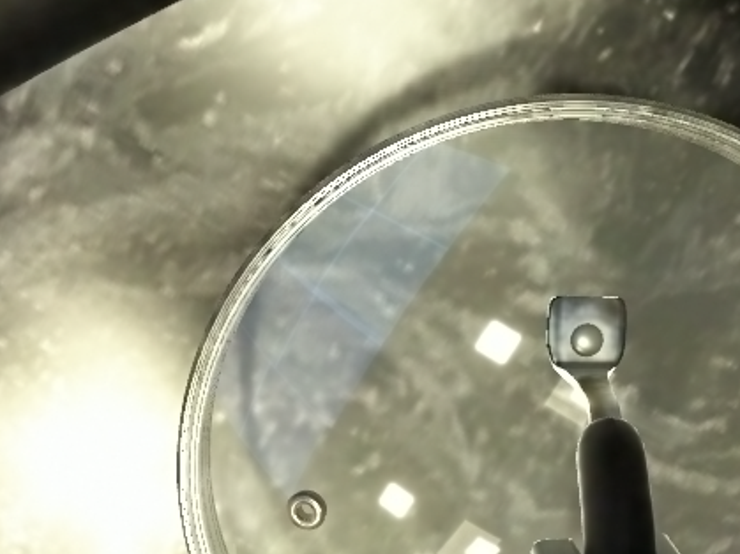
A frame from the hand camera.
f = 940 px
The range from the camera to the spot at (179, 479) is 202 millimetres.
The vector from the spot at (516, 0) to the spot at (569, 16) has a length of 12 millimetres.
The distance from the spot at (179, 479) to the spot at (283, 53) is 96 millimetres.
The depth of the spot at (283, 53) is 213 millimetres.
